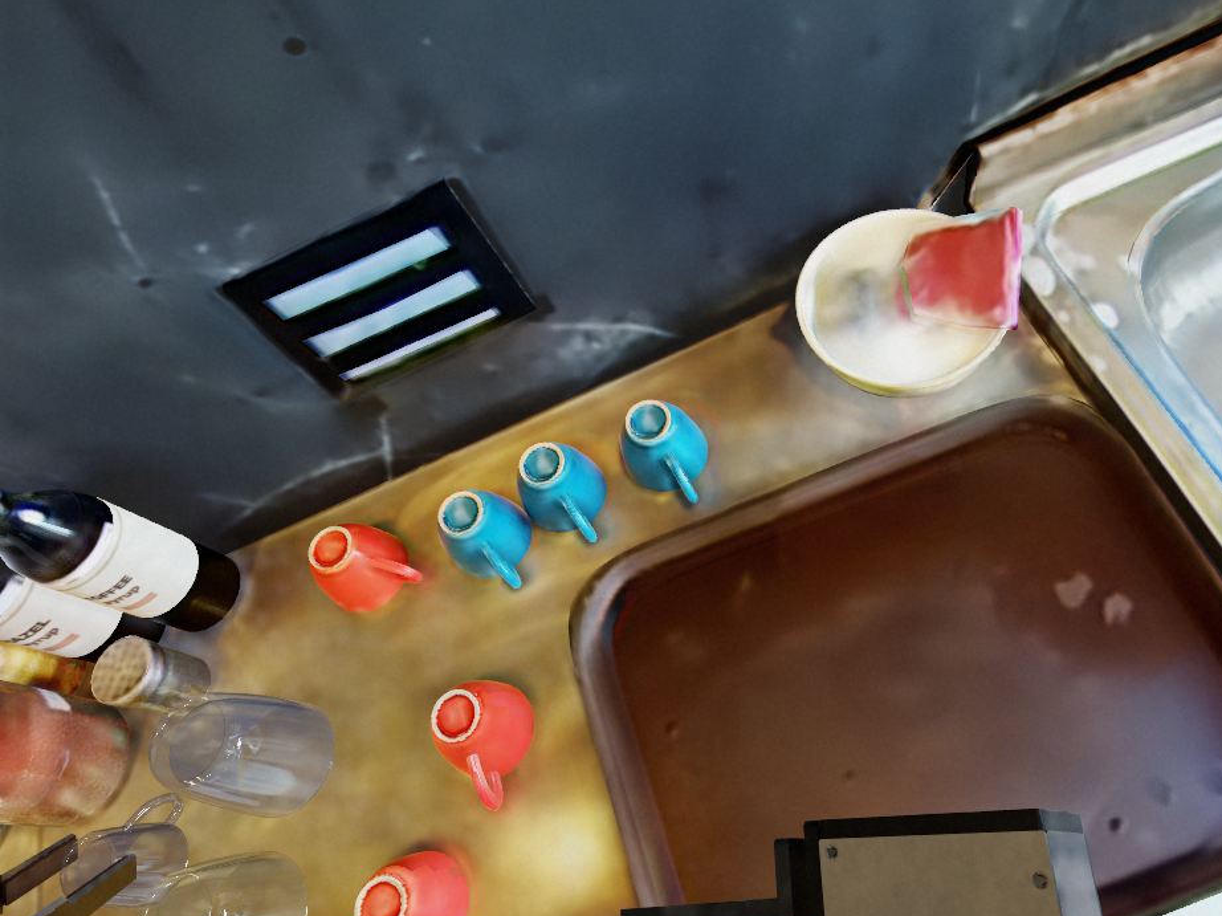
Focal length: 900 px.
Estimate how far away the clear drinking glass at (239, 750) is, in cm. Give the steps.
Real span ~ 11.9 cm
Edge pixels: (152, 734), (331, 768)
Span in the image = sqrt((331 - 152)**2 + (768 - 734)**2) = 182 px
Distance from the camera = focal length * real span / span in the image = 900 * 11.9 / 182 = 58.8 cm
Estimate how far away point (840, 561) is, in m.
0.63
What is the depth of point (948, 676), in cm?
57.7
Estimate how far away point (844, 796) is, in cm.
55.7
